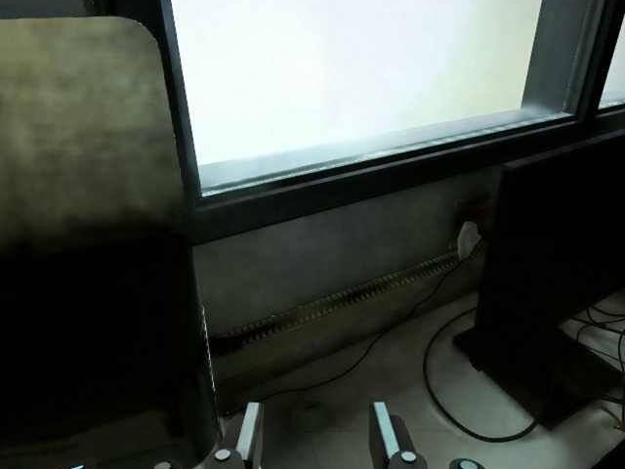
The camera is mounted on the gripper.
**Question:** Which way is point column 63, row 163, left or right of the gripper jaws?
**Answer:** Left

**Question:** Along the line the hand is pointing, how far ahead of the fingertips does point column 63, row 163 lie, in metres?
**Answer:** Approximately 0.172 m

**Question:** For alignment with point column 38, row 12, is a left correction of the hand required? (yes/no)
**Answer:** Yes

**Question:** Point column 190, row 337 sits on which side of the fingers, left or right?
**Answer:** Left

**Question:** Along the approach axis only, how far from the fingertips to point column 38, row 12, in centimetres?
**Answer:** Approximately 20.9 cm

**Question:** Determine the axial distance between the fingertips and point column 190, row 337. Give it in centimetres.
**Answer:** Approximately 10.2 cm

